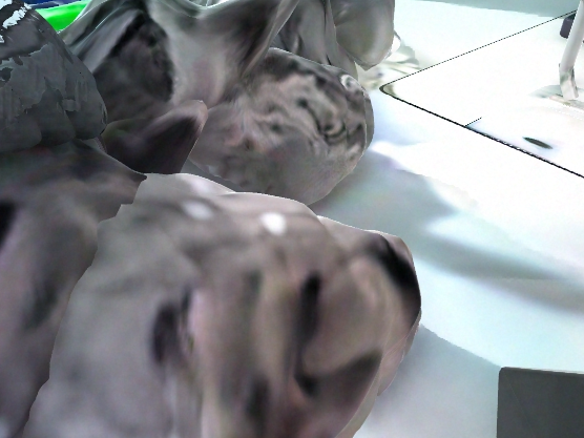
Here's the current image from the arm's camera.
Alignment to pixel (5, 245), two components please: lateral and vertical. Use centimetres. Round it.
Left by 5 centimeters, up by 2 centimeters

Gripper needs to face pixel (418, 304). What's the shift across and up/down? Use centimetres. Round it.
Right by 4 centimeters, up by 0 centimeters

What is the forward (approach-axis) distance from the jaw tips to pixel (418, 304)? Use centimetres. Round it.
~4 centimeters

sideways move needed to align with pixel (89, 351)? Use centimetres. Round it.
Left by 3 centimeters

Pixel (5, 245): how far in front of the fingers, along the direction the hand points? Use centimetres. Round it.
~2 centimeters

